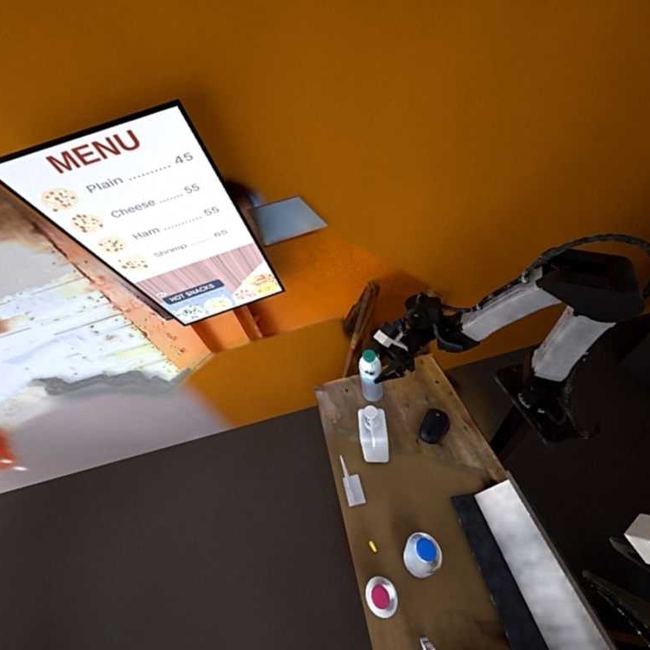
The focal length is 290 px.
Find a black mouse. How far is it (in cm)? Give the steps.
Position in the image: (434, 423)
Edges: (425, 441), (440, 410)
Span in the image = sqrt((440 - 425)^2 + (441 - 410)^2) = 34 px
Real span: about 9.0 cm
Distance = focal length * real span / span in the image = 290 * 9.0 / 34 = 76.8 cm
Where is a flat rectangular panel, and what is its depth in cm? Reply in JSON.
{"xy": [531, 614], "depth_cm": 50.6}
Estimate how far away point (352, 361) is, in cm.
177.0
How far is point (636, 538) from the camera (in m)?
0.252
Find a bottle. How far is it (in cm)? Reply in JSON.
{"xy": [376, 393], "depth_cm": 72.8}
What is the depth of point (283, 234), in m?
1.143
